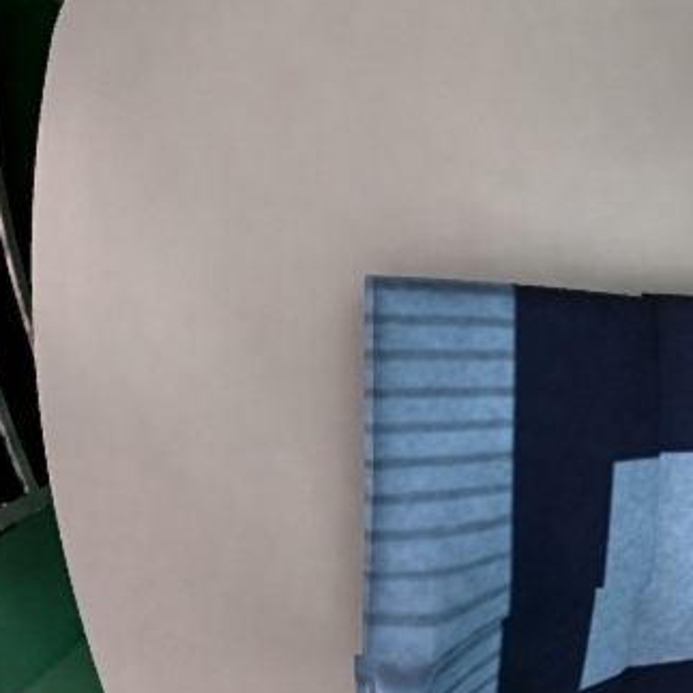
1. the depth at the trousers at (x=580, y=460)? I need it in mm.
115 millimetres
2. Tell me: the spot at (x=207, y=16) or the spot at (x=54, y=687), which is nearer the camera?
the spot at (x=207, y=16)
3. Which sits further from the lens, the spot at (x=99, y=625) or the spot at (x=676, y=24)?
the spot at (x=99, y=625)
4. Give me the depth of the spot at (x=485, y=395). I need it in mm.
110 millimetres
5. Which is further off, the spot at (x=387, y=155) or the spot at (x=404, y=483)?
the spot at (x=387, y=155)
